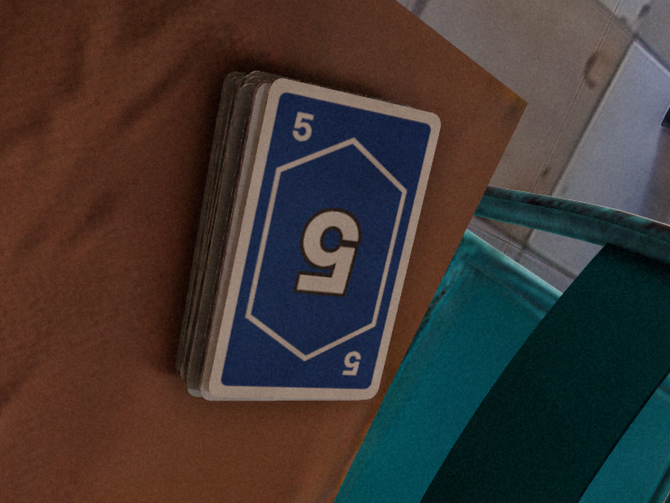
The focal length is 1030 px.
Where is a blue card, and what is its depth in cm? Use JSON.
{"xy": [336, 343], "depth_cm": 28.6}
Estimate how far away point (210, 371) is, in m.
0.27
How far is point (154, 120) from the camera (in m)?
0.26
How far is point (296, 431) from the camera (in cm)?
31.5
